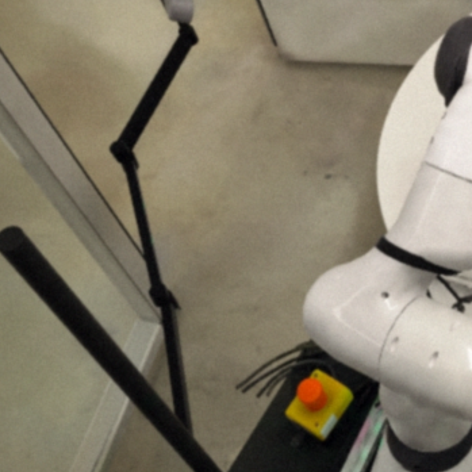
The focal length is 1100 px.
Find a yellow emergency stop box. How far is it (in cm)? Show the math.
Position in the image: (325, 432)
Endpoints: (294, 447), (339, 382)
Span in the image = √((339 − 294)² + (447 − 382)²) = 79 px
Real span ≈ 11.2 cm
Depth = focal length × real span ÷ span in the image = 1100 × 11.2 ÷ 79 = 155.9 cm
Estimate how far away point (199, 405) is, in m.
2.665
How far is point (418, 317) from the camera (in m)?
1.174
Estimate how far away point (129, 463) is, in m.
2.616
